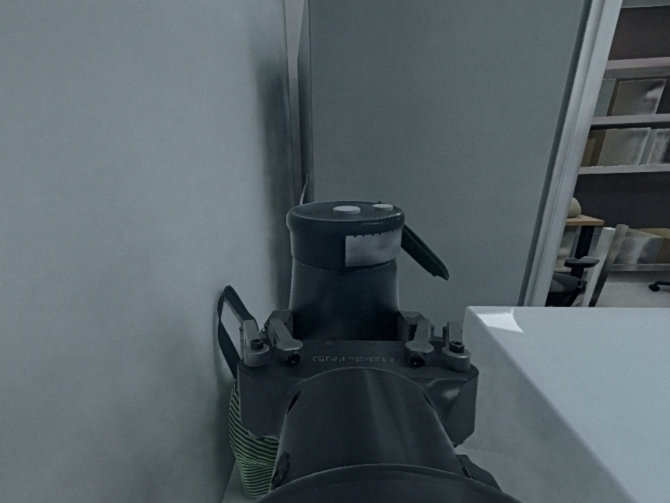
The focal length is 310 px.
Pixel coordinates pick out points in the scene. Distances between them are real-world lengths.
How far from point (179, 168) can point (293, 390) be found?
0.310m

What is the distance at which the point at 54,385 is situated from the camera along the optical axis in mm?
169

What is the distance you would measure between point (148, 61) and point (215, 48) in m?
0.195

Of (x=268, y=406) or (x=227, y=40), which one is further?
(x=227, y=40)

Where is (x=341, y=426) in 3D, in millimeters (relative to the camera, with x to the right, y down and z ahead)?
(1, 39, 66)

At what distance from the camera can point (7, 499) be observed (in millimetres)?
139

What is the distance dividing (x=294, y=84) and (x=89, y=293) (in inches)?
42.32

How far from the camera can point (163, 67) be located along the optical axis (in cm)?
30.2

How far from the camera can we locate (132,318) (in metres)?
0.242

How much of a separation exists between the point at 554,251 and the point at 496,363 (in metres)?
0.516

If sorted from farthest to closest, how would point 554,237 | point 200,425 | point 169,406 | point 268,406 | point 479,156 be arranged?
point 554,237 > point 479,156 > point 200,425 > point 169,406 > point 268,406

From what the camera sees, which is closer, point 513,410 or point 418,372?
point 418,372

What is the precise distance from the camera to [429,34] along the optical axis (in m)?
0.573

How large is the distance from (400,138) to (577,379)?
1.549 ft

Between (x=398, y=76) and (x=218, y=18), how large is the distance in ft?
1.031

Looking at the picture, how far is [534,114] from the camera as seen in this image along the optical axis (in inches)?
25.40

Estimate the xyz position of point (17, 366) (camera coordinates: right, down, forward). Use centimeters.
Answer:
(-17.3, 6.3, 14.8)

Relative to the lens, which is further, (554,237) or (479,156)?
(554,237)

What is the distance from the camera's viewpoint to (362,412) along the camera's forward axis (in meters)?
0.070

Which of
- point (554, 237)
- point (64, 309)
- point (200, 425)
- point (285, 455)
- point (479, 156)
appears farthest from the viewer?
point (554, 237)

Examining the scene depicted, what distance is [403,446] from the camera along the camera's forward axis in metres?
0.060

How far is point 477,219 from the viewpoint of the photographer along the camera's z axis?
691 millimetres

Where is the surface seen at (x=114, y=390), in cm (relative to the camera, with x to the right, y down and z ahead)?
(-17.2, 10.8, 21.7)
